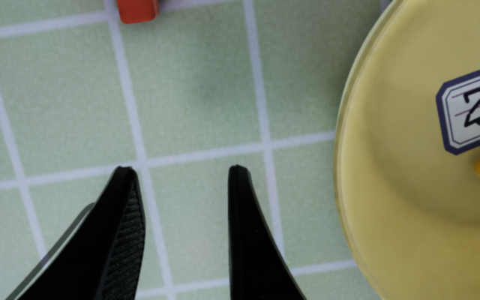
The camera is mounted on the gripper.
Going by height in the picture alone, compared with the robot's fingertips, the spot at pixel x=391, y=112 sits higher.
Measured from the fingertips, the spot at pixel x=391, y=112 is 71 millimetres away.
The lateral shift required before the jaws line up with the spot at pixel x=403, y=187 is 66 millimetres to the right.
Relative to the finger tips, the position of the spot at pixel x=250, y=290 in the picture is lower.
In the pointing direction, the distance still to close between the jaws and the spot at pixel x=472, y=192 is 27 millimetres.
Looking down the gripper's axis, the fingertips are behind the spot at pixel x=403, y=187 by 27 millimetres.
